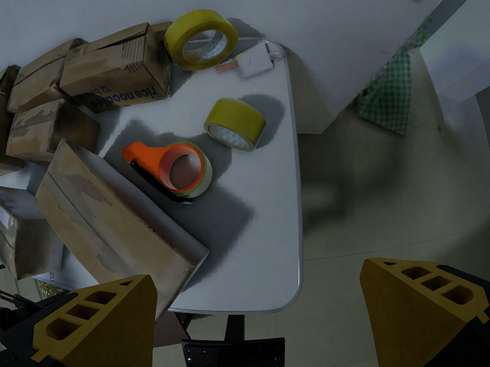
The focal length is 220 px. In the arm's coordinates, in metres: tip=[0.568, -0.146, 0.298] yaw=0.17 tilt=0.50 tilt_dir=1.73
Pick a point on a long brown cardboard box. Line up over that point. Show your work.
Long brown cardboard box: at (115, 237)
Spot straight below the gripper: (249, 225)
Error right in the image: about -0.185 m
Error up in the image: about -0.003 m
Image right, in the arm's axes = (cos(yaw), sin(yaw)) = (cos(0.17), sin(0.17)) = (0.986, 0.169)
Image up, in the arm's axes = (-sin(yaw), cos(yaw)) = (-0.169, 0.986)
Move = error right * image right + error up * image up = -0.185 * (0.986, 0.169) + (-0.003) * (-0.169, 0.986) = (-0.182, -0.034) m
Target = tip + move = (0.568, -0.146) + (-0.182, -0.034) = (0.386, -0.180) m
Length of the move = sqrt((-0.182)^2 + (-0.034)^2) = 0.185 m
Lined up already (within 0.02 m)? 0.185 >= 0.02, so no
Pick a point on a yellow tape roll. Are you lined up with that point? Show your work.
Yellow tape roll: at (196, 62)
Spot straight below the gripper: (249, 225)
Error right in the image: about -0.087 m
Error up in the image: about 0.322 m
Image right, in the arm's axes = (cos(yaw), sin(yaw)) = (cos(0.17), sin(0.17)) = (0.986, 0.169)
Image up, in the arm's axes = (-sin(yaw), cos(yaw)) = (-0.169, 0.986)
Move = error right * image right + error up * image up = -0.087 * (0.986, 0.169) + 0.322 * (-0.169, 0.986) = (-0.140, 0.303) m
Target = tip + move = (0.568, -0.146) + (-0.140, 0.303) = (0.428, 0.157) m
Length of the move = sqrt((-0.140)^2 + 0.303^2) = 0.334 m
Lined up (within 0.02 m)? 0.334 >= 0.02, so no
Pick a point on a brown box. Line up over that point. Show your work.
Brown box: at (94, 64)
Spot straight below the gripper: (249, 225)
Error right in the image: about -0.254 m
Error up in the image: about 0.286 m
Image right, in the arm's axes = (cos(yaw), sin(yaw)) = (cos(0.17), sin(0.17)) = (0.986, 0.169)
Image up, in the arm's axes = (-sin(yaw), cos(yaw)) = (-0.169, 0.986)
Move = error right * image right + error up * image up = -0.254 * (0.986, 0.169) + 0.286 * (-0.169, 0.986) = (-0.299, 0.239) m
Target = tip + move = (0.568, -0.146) + (-0.299, 0.239) = (0.269, 0.093) m
Length of the move = sqrt((-0.299)^2 + 0.239^2) = 0.383 m
Lined up already (within 0.02 m)? 0.383 >= 0.02, so no
